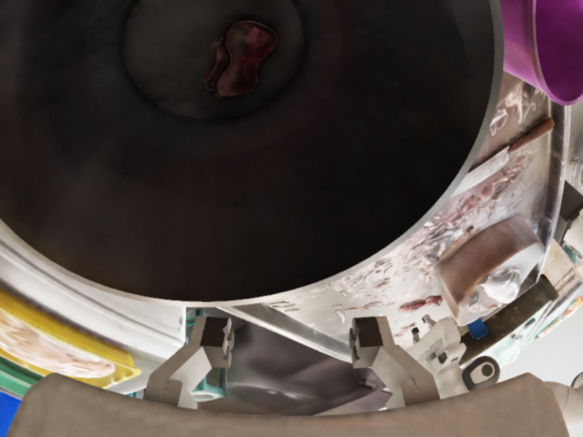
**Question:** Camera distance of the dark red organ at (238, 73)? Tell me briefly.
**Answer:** I'd estimate 0.250 m.

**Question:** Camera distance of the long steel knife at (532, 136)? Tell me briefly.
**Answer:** I'd estimate 0.394 m.

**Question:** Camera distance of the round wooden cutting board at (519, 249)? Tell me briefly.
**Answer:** I'd estimate 0.512 m.

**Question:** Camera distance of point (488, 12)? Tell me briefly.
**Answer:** I'd estimate 0.076 m.

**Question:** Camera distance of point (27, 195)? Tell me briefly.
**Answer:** I'd estimate 0.109 m.

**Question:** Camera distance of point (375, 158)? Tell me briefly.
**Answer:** I'd estimate 0.179 m.

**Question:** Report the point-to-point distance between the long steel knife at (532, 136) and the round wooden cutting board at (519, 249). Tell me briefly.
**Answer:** Estimated: 0.271 m.

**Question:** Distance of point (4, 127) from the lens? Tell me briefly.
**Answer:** Somewhere near 0.092 m.

